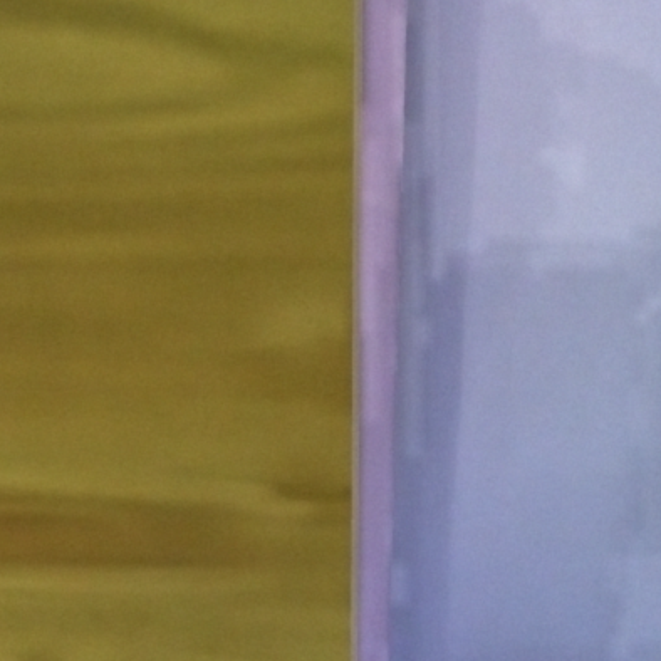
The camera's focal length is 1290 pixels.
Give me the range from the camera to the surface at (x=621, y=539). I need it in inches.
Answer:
4.3 in
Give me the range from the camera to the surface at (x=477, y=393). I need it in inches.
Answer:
3.7 in
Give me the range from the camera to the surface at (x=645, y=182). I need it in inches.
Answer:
3.5 in
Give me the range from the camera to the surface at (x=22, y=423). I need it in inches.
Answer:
11.0 in
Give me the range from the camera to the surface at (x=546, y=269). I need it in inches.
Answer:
3.6 in
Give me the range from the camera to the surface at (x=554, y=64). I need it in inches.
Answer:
3.2 in
